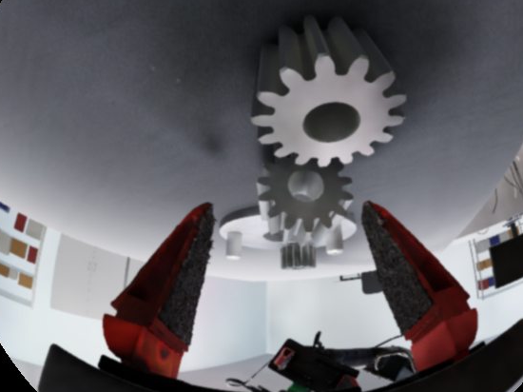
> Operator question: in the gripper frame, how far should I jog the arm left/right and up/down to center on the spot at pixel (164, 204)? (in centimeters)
You'd move 10.0 cm to the left and 3.8 cm down.
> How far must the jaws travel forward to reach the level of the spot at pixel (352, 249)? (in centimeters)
15.5 cm.
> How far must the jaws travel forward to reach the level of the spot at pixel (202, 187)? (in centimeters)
4.5 cm.
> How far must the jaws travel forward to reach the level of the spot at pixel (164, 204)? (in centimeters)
6.2 cm.
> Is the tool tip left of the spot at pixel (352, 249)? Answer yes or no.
yes
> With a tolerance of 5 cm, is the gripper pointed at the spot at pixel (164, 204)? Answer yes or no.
no
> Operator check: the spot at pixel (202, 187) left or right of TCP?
For the spot at pixel (202, 187), it's left.
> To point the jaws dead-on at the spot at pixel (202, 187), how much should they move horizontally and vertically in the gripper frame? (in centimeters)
The alignment correction needed for the spot at pixel (202, 187) in gripper coordinates is 5.6 cm to the left and 1.1 cm down.
